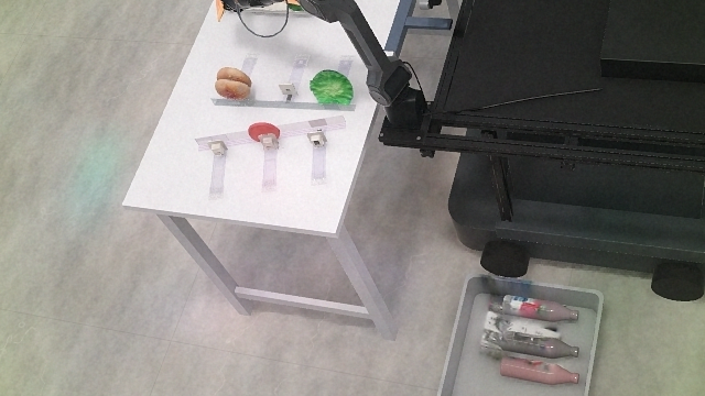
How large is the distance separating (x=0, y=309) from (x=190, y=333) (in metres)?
0.74

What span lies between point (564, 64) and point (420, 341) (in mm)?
961

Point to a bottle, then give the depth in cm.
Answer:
(538, 349), 266.1 cm

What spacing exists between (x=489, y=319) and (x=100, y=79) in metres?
1.89

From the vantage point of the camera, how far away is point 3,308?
10.761 ft

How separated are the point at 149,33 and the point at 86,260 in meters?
1.03

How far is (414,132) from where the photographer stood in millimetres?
2280

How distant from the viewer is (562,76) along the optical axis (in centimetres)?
230.8

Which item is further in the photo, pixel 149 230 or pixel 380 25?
pixel 149 230

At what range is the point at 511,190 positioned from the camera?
2725 millimetres

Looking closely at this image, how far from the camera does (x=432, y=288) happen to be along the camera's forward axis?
2.91 metres

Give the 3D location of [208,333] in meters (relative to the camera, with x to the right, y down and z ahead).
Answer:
(-0.459, 0.434, 3.021)

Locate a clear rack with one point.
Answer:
(316, 132)

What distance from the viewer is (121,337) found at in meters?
3.10

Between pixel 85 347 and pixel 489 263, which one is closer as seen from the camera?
pixel 489 263

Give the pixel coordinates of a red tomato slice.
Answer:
(252, 132)

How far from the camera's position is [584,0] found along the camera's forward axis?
7.923ft

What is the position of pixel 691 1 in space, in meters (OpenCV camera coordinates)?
(0.802, -0.466, 2.242)

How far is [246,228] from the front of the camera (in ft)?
10.50
